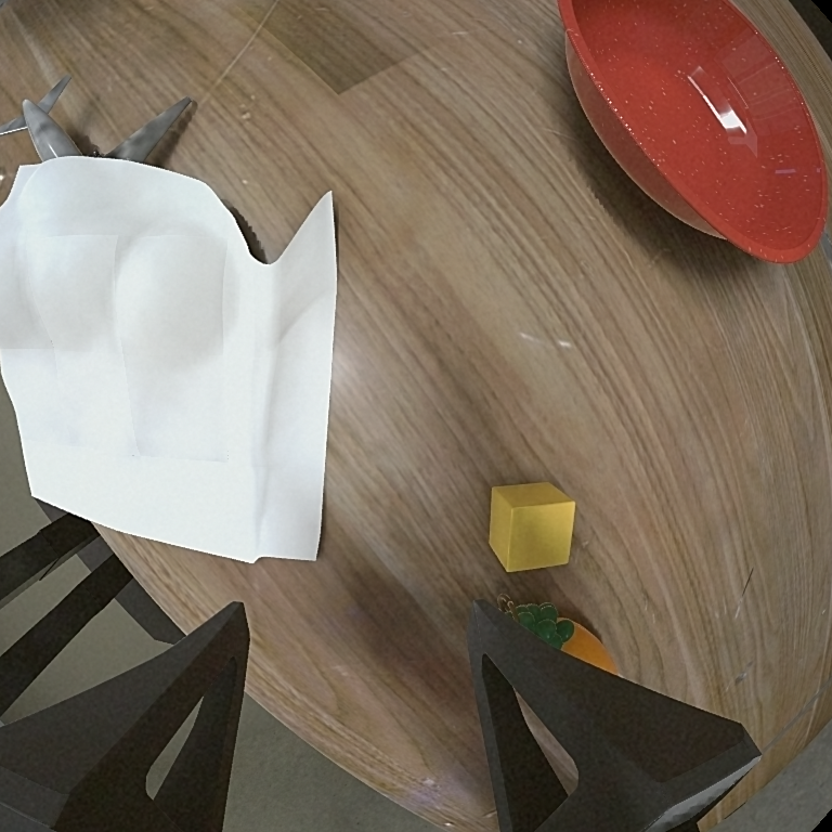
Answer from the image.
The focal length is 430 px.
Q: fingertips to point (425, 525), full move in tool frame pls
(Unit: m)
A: right: 0.029 m, down: 0.014 m, forward: 0.070 m
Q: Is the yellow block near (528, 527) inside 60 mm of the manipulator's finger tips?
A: no
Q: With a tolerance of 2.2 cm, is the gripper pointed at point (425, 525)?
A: no
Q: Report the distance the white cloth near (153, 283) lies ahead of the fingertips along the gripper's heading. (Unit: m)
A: roughly 0.056 m
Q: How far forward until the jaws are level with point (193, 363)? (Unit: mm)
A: roughly 67 mm
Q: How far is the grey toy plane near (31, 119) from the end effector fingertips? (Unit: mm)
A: roughly 229 mm
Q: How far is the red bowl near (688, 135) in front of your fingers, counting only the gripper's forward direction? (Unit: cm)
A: roughly 9.0 cm
